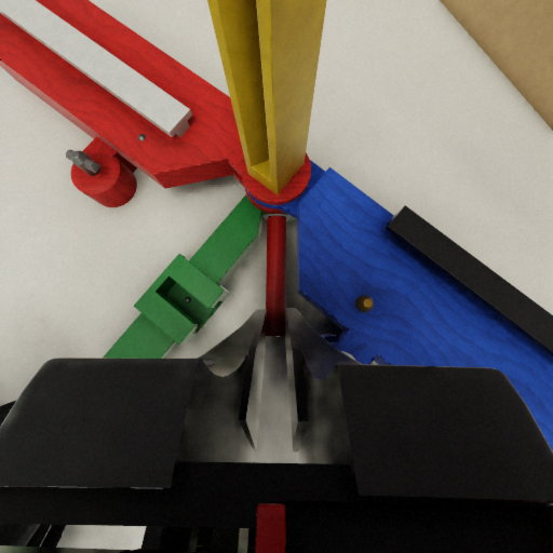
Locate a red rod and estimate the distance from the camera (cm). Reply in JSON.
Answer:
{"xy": [273, 308], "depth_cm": 14.5}

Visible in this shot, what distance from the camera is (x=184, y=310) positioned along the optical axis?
0.15 meters

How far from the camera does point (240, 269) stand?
0.532ft

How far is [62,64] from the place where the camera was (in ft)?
0.48

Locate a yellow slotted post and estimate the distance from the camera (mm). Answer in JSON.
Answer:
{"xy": [258, 77], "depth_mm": 83}

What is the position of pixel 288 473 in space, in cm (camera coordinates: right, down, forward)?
(0.1, 2.0, 2.8)

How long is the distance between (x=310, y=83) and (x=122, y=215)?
136mm

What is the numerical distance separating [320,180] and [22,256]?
182mm

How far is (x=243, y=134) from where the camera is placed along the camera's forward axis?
0.10m

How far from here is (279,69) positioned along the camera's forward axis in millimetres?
69

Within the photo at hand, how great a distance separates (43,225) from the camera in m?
0.17

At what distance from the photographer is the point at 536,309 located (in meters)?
0.11

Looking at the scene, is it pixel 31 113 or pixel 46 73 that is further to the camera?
pixel 31 113

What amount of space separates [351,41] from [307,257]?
0.17 meters

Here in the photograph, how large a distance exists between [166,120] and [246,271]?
0.09 m

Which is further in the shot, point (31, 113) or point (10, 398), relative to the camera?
point (31, 113)

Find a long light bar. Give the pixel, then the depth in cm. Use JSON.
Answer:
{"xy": [83, 66], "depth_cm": 13.8}

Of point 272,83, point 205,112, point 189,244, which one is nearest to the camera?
point 272,83

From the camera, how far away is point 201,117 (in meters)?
0.14

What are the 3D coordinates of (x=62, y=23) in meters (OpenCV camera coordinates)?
(-0.112, -0.133, 0.142)
